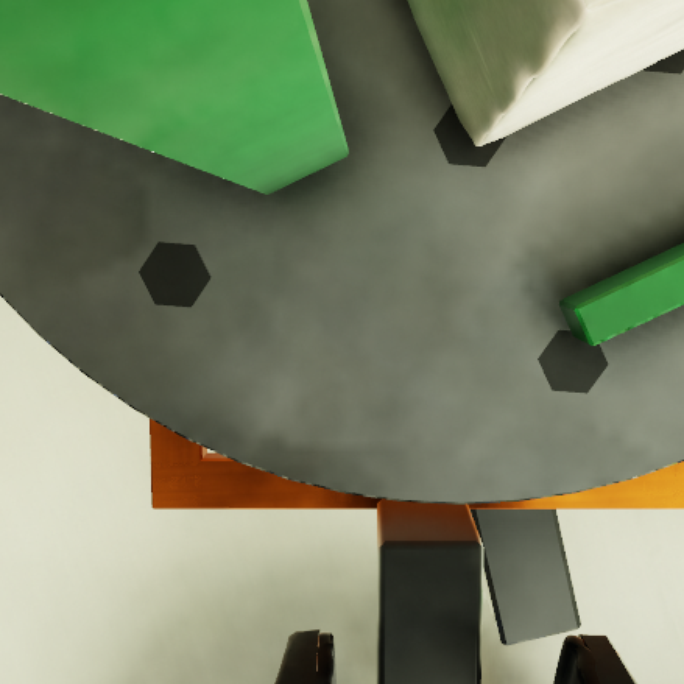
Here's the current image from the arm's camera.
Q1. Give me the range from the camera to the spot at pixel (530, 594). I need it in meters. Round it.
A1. 0.15 m.

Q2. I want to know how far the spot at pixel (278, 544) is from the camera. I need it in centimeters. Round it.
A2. 21 cm.

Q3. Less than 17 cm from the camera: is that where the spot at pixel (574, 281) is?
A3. Yes.

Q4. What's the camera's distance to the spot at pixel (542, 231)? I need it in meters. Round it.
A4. 0.07 m.

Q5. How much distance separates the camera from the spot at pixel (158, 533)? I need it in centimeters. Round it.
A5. 21 cm.

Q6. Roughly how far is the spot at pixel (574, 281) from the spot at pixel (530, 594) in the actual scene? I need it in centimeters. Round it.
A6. 9 cm.

